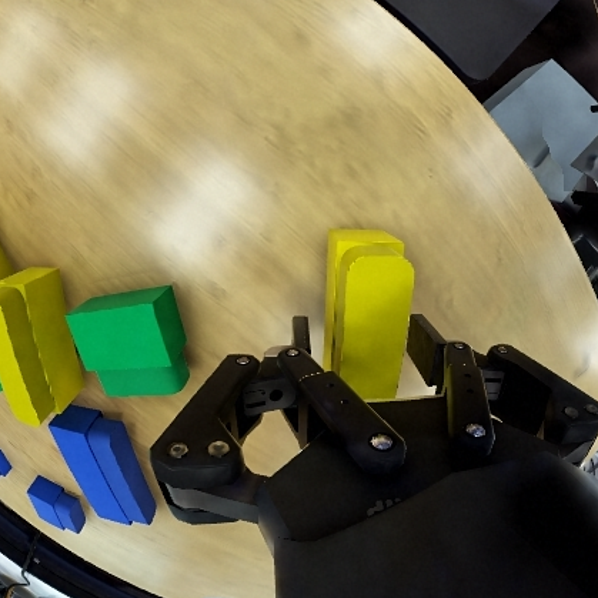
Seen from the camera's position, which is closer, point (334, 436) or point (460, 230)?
point (334, 436)

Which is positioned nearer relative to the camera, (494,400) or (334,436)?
(334,436)

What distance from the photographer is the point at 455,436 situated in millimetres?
71

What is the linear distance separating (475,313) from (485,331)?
1.8 centimetres

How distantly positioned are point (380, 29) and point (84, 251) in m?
0.224

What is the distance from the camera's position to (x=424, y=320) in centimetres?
15.7

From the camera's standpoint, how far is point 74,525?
0.257 metres

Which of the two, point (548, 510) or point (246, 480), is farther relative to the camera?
point (246, 480)

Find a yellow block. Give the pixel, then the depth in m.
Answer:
(49, 351), 0.172 m

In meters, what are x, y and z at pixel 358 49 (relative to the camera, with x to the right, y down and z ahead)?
(0.033, -0.136, 0.142)

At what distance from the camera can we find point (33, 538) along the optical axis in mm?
378

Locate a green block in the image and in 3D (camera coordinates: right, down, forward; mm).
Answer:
(140, 361), at (-89, 36, 170)

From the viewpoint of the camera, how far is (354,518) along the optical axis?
57mm

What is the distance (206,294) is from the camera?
7.48 inches

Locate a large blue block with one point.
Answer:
(114, 460)

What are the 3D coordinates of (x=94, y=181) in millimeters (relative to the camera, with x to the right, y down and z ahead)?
(-124, -69, 165)

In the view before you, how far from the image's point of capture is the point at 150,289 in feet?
0.608

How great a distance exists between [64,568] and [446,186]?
84.3 centimetres

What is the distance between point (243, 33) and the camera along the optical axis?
0.138 m

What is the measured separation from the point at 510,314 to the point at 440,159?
0.118m
